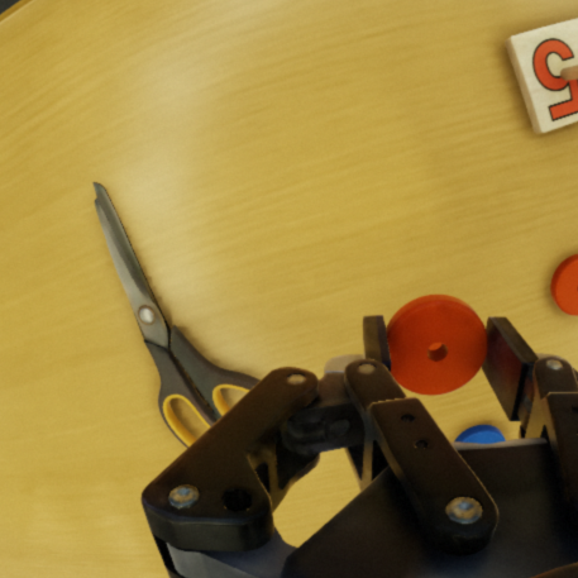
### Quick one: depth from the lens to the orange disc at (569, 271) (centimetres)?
23.2 cm

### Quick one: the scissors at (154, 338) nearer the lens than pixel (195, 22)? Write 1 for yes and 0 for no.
0

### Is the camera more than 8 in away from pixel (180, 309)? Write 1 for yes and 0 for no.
1

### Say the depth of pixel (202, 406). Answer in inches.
11.3 in

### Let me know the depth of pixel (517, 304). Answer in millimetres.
252 mm

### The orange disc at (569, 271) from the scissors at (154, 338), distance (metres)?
0.248 m

